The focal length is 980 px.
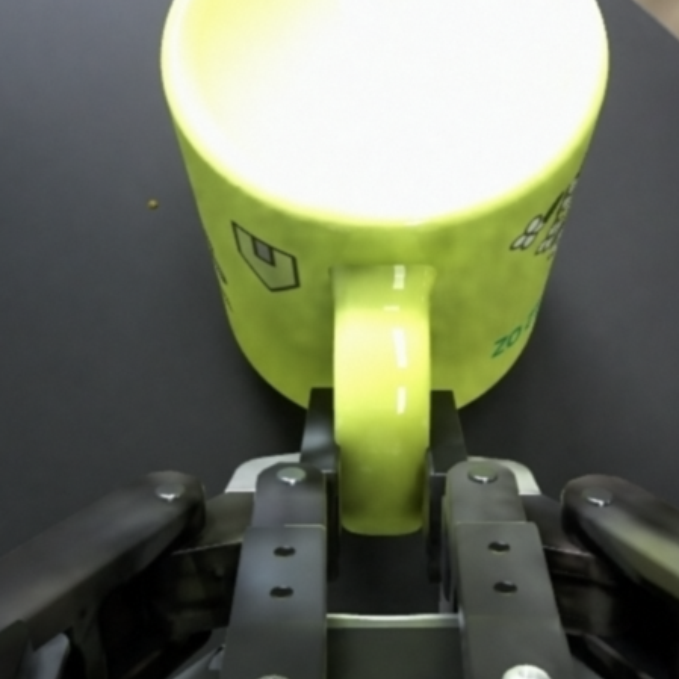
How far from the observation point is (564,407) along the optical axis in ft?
0.89

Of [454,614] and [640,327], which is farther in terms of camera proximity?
[640,327]

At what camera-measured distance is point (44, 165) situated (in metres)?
0.29

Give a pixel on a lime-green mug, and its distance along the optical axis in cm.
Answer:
[331,204], 16.4 cm

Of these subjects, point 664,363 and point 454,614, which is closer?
point 454,614

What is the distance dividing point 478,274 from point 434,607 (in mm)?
115

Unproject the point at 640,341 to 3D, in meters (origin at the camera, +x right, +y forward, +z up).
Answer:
(0.085, 0.274, 0.000)

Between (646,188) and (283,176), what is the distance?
0.15 metres

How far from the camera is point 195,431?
0.892 feet

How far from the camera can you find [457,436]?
0.18 meters

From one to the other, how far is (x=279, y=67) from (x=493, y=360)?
3.57 inches

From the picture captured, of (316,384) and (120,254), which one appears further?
(120,254)

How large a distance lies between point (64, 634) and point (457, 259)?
9.0cm

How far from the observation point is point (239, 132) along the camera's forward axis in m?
0.17

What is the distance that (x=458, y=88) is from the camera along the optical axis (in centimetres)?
17.7

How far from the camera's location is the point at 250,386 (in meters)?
0.27

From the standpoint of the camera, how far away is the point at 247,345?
0.24 metres

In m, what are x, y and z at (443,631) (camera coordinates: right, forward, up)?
(0.014, 0.128, -0.038)
